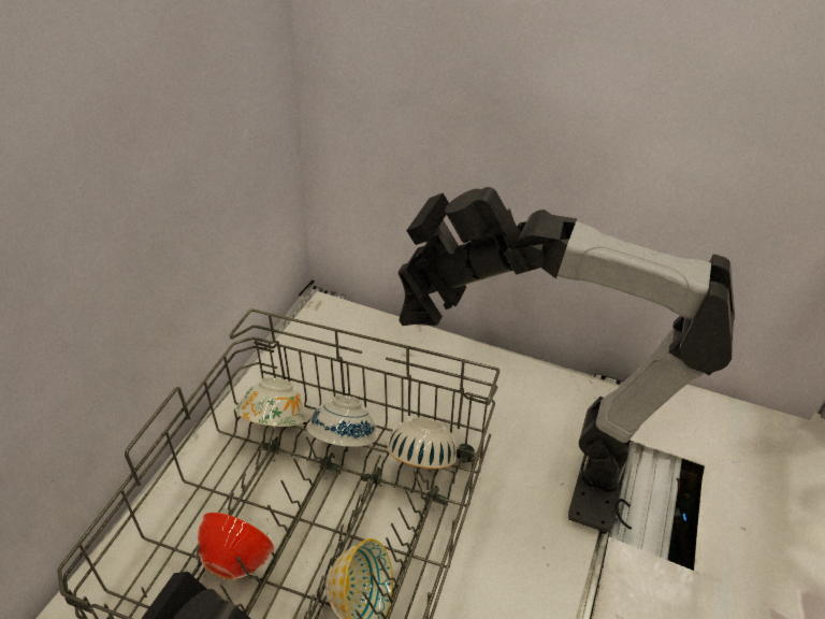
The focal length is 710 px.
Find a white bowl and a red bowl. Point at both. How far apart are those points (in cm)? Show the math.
White bowl: pixel (353, 425), depth ≈ 113.1 cm
Red bowl: pixel (252, 550), depth ≈ 96.6 cm
Difference in the image plane ≈ 19.1 cm
Depth difference = 113.1 − 96.6 = 16.5 cm
Straight-line distance = √(difference in the image plane² + depth difference²) = √(19.1² + 16.5²) = 25.2 cm
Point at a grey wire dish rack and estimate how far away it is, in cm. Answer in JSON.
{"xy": [463, 450], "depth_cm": 118.5}
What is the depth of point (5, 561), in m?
0.939
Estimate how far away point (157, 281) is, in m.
1.080
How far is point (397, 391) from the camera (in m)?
1.344
